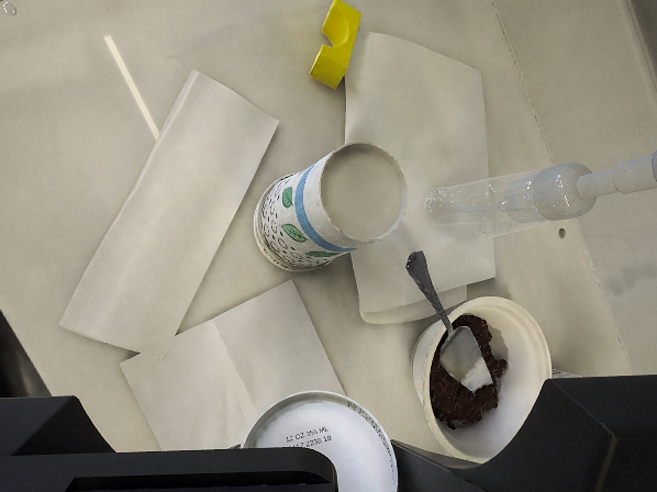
[request] how far apart the metal serving utensil at (458, 344) and the yellow arch block at (341, 24)
Measure in cm.
[reply] 32.6 cm
[request] When you look at this picture and think about how far things are from the camera, which would you say is nearer, the metal serving utensil at (458, 344) or the folded white napkin at (154, 242)?
[reply] the folded white napkin
[request] What distance is the yellow arch block at (341, 24) from the camera at? Measure in cm.
[reply] 31.3 cm
[request] Tell me how far into the scene the clear pump bottle at (466, 207) sits, measured from the camera. Measure in cm.
[reply] 31.6 cm
[request] If you measured from the camera, would the surface at (532, 56) or the surface at (421, 474) be closer?
[reply] the surface at (421, 474)
[request] Identify whichever of the surface at (453, 252) and the surface at (549, 228) lies farther from the camera.
[reply] the surface at (549, 228)
